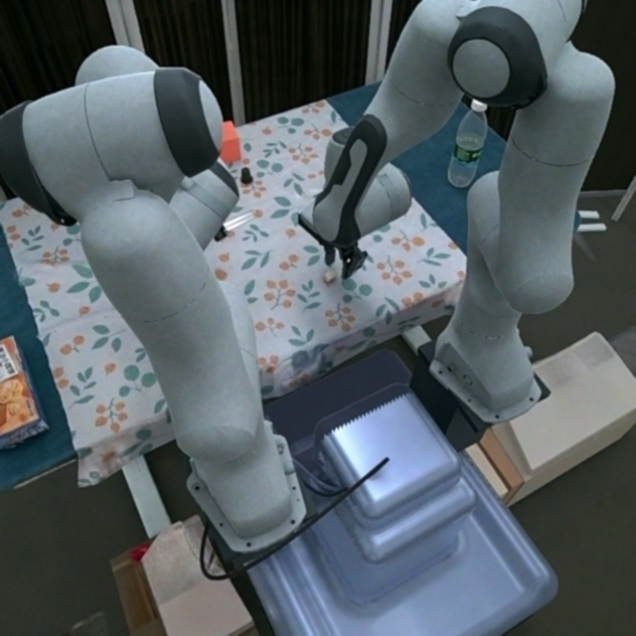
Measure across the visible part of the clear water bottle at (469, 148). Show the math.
True size ~ 6.3 cm
Opposite edges: (454, 144), (480, 152)
Size in pixels = sqrt((480 - 454)**2 + (152 - 144)**2) = 27 px
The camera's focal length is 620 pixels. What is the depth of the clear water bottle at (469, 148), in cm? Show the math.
Depth = focal length * true size / size in pixels = 620 * 6.3 / 27 = 144.7 cm
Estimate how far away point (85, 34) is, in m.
1.48
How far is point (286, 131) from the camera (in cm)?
164.2
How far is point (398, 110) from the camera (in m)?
0.85
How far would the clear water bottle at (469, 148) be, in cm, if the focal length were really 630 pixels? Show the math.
Depth = focal length * true size / size in pixels = 630 * 6.3 / 27 = 147.0 cm
